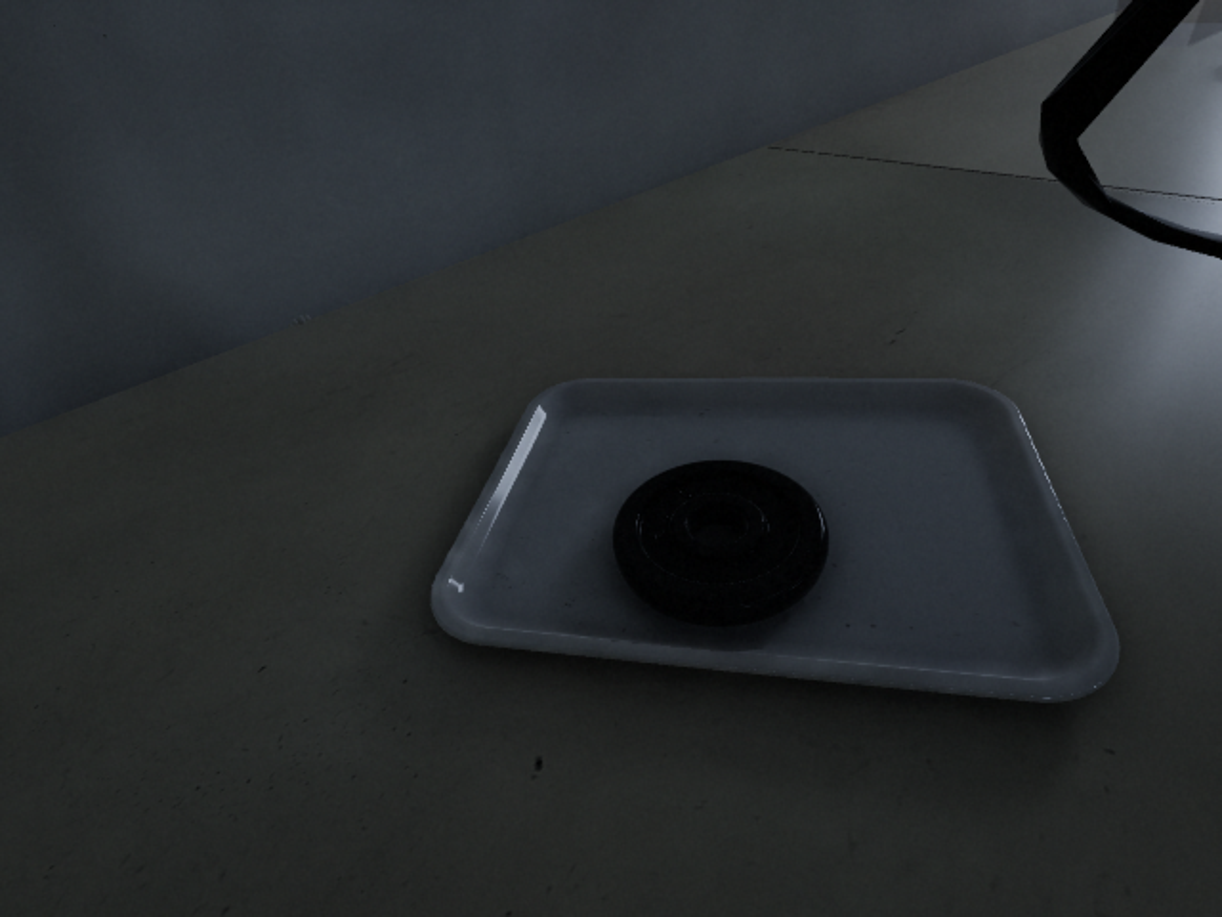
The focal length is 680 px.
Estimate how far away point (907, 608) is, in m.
0.268
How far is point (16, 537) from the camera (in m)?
0.390
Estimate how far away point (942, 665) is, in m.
0.245
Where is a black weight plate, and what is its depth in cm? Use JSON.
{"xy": [730, 488], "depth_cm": 31.9}
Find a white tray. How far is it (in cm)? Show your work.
Pixel: (948, 528)
Endpoints: (483, 489), (1080, 549)
Span in the image = sqrt((1080 - 483)^2 + (549 - 489)^2) = 600 px
Real span ≈ 26.4 cm
Depth = focal length * real span / span in the image = 680 * 26.4 / 600 = 29.9 cm
